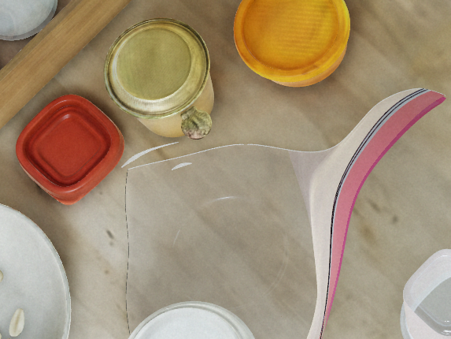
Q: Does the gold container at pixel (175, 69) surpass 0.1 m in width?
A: No.
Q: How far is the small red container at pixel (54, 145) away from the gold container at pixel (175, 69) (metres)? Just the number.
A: 0.12
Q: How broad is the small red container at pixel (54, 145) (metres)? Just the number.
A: 0.07
